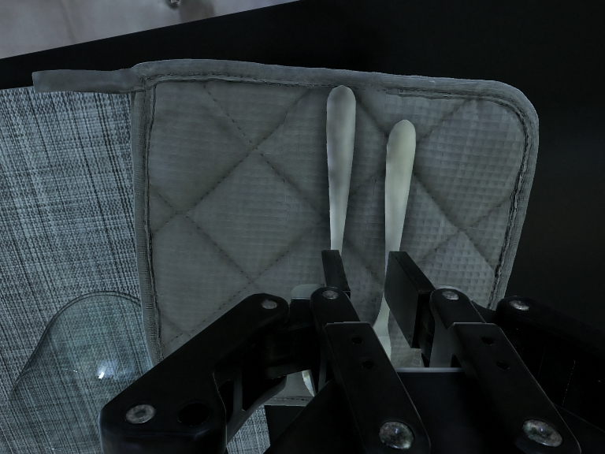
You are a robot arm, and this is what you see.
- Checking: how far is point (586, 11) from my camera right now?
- 30.6 centimeters
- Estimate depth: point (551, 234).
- 36.3 centimeters
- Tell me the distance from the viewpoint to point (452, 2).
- 30.0 centimeters
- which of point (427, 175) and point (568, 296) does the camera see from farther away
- point (568, 296)
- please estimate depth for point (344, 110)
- 19.9 centimeters
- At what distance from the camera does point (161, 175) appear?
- 21.1 centimeters
